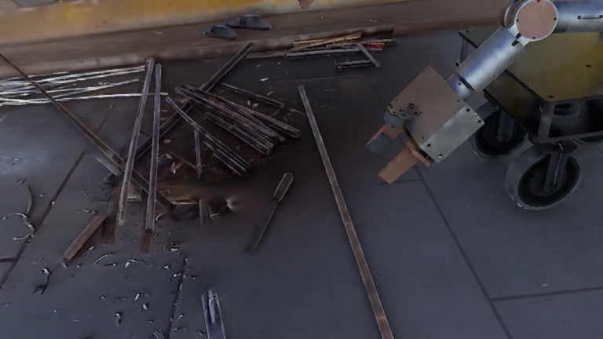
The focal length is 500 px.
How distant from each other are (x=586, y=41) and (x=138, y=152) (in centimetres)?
138.1

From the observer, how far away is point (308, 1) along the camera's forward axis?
147.2 centimetres

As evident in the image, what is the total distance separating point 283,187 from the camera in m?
1.466

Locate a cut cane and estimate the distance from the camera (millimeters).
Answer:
[248, 116], 1841 millimeters

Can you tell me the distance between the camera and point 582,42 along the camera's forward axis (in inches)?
49.69

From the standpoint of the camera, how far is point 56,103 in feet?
6.760

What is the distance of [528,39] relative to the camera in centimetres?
68.5

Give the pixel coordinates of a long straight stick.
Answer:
(224,67)

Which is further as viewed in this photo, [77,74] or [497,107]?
[77,74]

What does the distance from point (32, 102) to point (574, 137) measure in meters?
2.063

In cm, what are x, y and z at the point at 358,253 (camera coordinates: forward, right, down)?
(122.2, 13.9, 20.6)

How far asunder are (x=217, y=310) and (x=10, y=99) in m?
1.623

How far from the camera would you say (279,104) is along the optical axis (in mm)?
1949

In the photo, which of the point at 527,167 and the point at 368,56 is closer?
the point at 527,167

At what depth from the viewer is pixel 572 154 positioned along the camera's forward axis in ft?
3.998

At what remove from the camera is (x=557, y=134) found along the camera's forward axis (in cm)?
108.4

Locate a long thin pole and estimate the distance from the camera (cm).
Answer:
(153, 164), 155.6 cm

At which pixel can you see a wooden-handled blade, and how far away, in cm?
[284,185], 147.5 cm

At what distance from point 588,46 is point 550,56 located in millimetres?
115

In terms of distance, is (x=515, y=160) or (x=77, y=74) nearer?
(x=515, y=160)

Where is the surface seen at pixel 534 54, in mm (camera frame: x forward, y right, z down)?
(1225, 569, -281)
